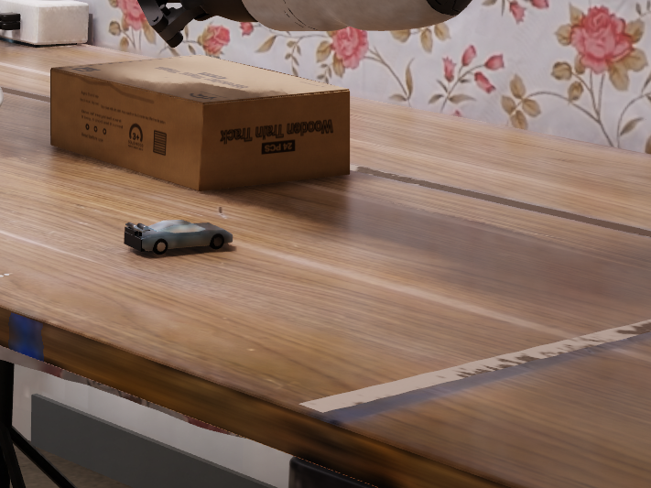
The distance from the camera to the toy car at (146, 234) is 1.3 metres.
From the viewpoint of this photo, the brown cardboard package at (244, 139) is 1.5 metres away.
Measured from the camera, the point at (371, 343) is 1.1 metres away.
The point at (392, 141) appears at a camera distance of 1.8 metres.
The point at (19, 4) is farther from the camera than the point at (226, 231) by 0.9 metres.
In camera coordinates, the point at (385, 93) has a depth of 2.0 metres.
